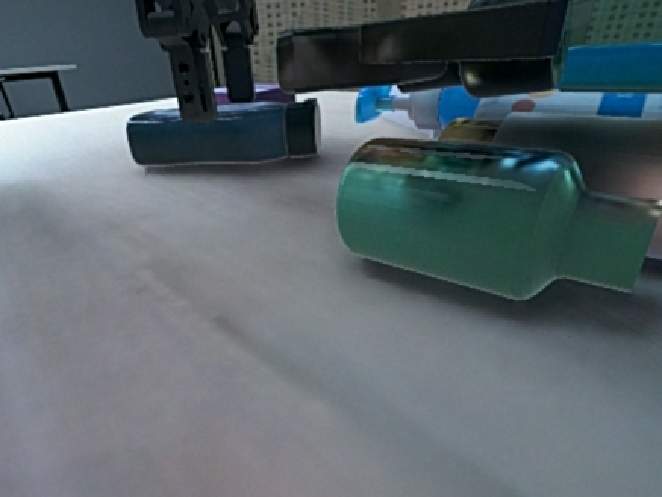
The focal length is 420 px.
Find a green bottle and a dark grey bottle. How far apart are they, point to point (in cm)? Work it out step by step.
Green bottle: at (488, 226), depth ≈ 11.0 cm
Dark grey bottle: at (235, 140), depth ≈ 27.6 cm
Gap across the image ≈ 12.1 cm
Depth gap = 27.6 - 11.0 = 16.6 cm
Distance = √(gap across the image² + depth gap²) = √(12.1² + 16.6²) = 20.5 cm
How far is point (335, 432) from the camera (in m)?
0.09
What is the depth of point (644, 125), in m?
0.13
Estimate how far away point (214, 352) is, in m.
0.12
